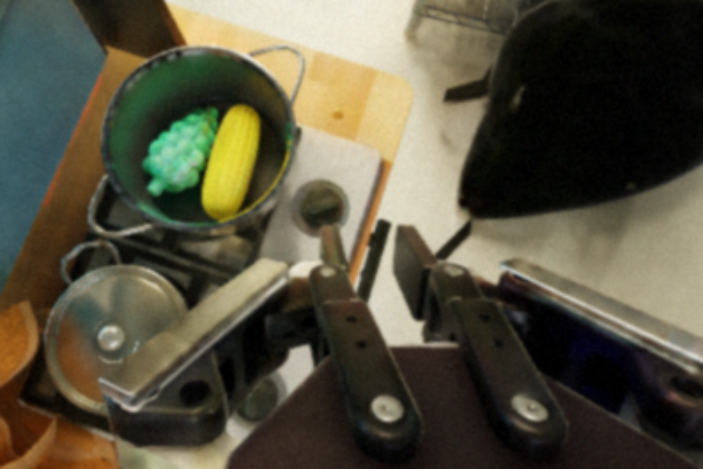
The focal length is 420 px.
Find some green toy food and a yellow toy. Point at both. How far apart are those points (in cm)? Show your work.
Green toy food: pixel (177, 170), depth: about 30.5 cm
Yellow toy: pixel (224, 179), depth: about 30.6 cm
Gap in the image plane: about 3.3 cm
Depth gap = 30.6 - 30.5 = 0.1 cm
Straight-line distance = sqrt(gap in the image plane^2 + depth gap^2) = sqrt(3.3^2 + 0.1^2) = 3.3 cm
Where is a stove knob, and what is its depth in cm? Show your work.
Pixel: (328, 211)
Edges: (301, 214), (341, 200)
Size in the image = sqrt((341 - 301)^2 + (214 - 200)^2) = 42 px
Real size: about 3.5 cm
Distance = focal length * real size / size in the image = 420 * 3.5 / 42 = 35.0 cm
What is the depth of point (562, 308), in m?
0.109
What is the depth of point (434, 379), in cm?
8.9
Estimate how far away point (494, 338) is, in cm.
9.2
